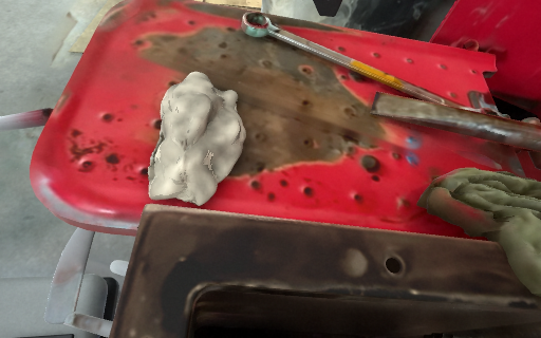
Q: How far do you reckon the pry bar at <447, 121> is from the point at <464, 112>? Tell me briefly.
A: Approximately 18 mm.
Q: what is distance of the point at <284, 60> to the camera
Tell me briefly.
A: I'd say 322 mm.
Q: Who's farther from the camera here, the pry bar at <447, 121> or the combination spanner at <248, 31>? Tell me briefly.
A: I think the combination spanner.
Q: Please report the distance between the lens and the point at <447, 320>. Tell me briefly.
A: That's 305 mm.
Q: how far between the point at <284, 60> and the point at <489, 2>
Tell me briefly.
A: The distance is about 239 mm.
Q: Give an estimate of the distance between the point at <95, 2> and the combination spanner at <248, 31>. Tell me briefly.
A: Roughly 1647 mm in a straight line.
